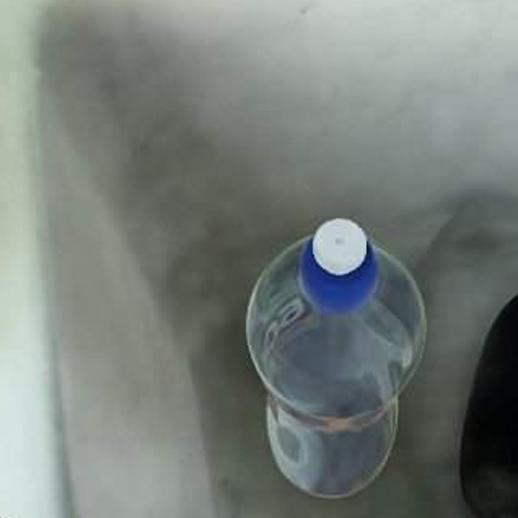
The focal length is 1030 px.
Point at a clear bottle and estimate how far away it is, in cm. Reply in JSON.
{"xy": [341, 442], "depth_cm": 40.4}
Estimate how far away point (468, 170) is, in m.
0.437
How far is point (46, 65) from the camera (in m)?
0.290
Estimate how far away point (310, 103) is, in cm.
36.8
